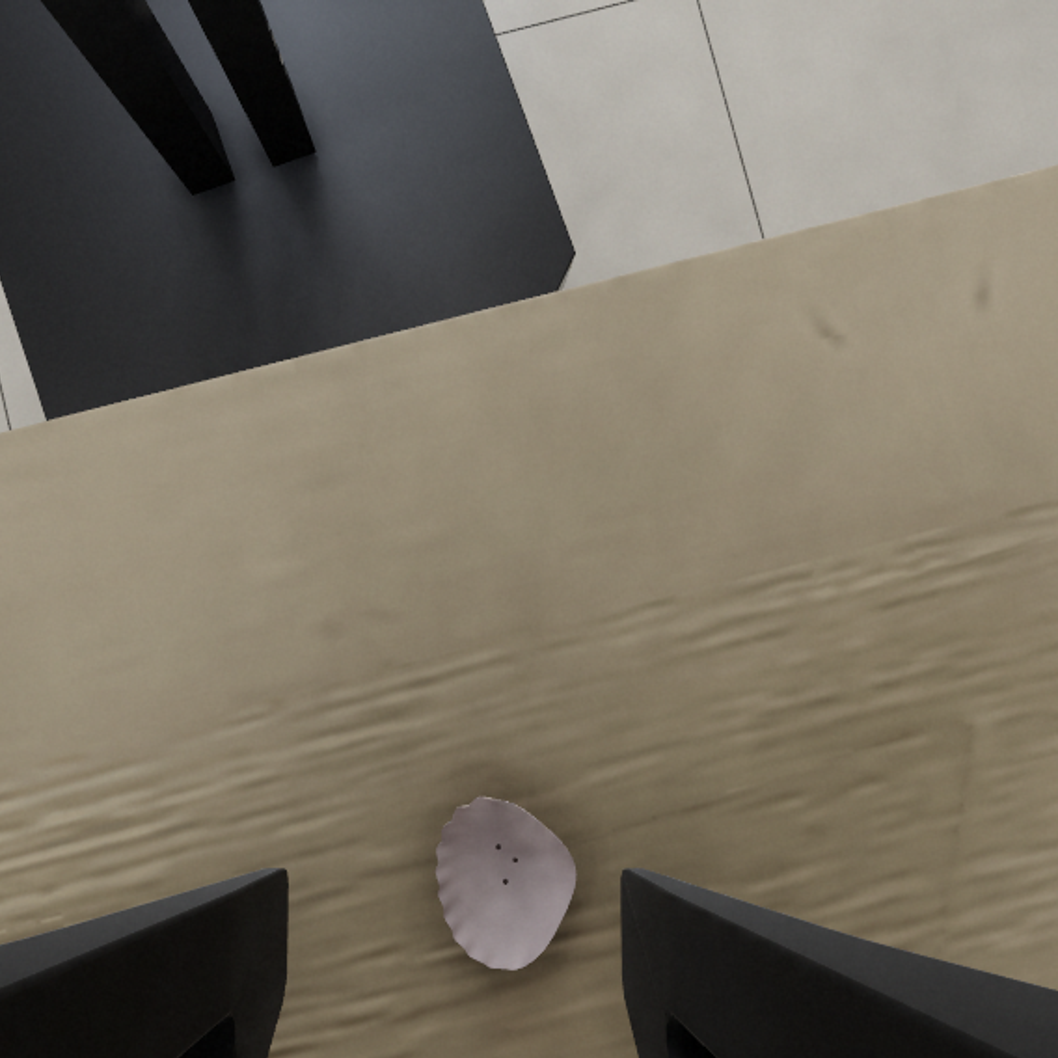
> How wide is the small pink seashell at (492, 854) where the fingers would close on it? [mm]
~24mm
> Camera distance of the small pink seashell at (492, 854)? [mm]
~99mm
